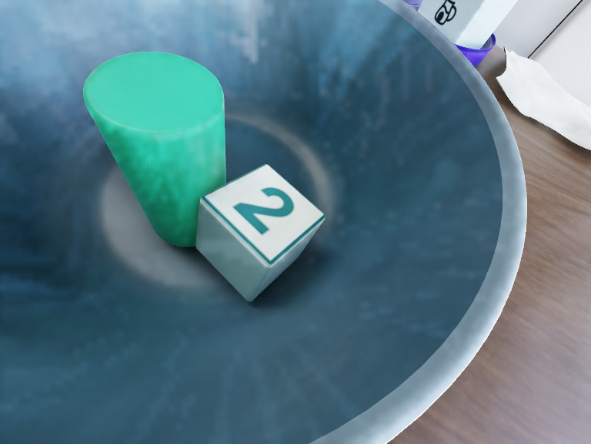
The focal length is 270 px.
### What depth would a depth sensor at the camera report for the number block @ (250,214)?
approx. 81 millimeters

### Next, the distance between the surface at (275,166) and the number block @ (250,214).
approx. 62 millimeters

### For this image, determine the depth of the surface at (328,163).
approx. 136 millimeters

### Would you say the surface at (435,77) is behind the surface at (275,166), depth-wise, from the camera's view?
no

### What's the spatial distance between the surface at (39,391) and the surface at (435,77)?
approx. 136 millimeters

### Tell me the distance from the viewpoint to the surface at (39,391).
approx. 45 millimeters

### What's the distance from my viewpoint to the surface at (551,102)?
approx. 231 millimeters

### Is the surface at (189,212) less than 200 millimeters away from where the picture was taken?
yes

